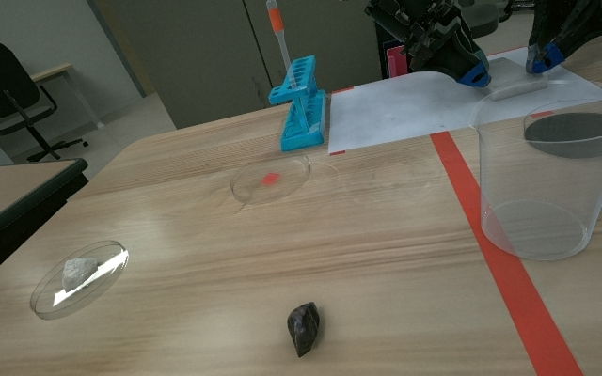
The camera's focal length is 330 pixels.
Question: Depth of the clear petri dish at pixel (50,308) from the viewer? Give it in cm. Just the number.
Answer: 31.1

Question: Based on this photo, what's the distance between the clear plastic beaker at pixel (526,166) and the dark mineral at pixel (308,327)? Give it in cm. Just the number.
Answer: 15.5

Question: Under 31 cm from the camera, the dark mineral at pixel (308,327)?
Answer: yes

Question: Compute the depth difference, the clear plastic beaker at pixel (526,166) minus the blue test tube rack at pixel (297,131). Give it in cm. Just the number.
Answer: -26.2

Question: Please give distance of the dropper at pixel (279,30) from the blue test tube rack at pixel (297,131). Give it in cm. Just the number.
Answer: 12.3

